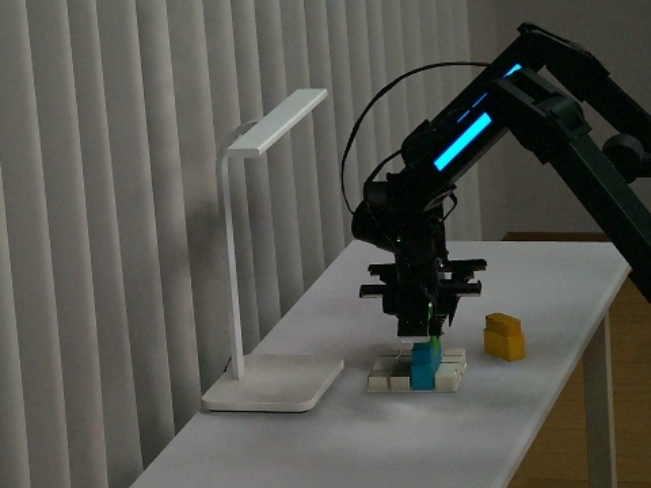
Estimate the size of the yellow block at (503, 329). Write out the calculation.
Real size: about 7.1 cm
Endpoints: (502, 313), (505, 360)
Size in the image = sqrt((505 - 502)^2 + (360 - 313)^2) = 47 px
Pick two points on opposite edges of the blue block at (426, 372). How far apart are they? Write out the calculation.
Real size: about 6.5 cm
Endpoints: (426, 344), (426, 390)
Size in the image = 390 - 344 = 46 px
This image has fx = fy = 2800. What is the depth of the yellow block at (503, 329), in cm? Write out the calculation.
Depth = focal length * real size / size in the image = 2800 * 7.1 / 47 = 423.0 cm
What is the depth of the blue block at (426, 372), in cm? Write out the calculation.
Depth = focal length * real size / size in the image = 2800 * 6.5 / 46 = 395.7 cm
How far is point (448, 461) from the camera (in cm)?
372.0
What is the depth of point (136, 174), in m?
3.882
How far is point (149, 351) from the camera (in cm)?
395.2
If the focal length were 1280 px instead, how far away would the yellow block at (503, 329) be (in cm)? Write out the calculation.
Depth = focal length * real size / size in the image = 1280 * 7.1 / 47 = 193.4 cm
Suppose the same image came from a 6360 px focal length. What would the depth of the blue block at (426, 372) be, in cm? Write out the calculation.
Depth = focal length * real size / size in the image = 6360 * 6.5 / 46 = 898.7 cm
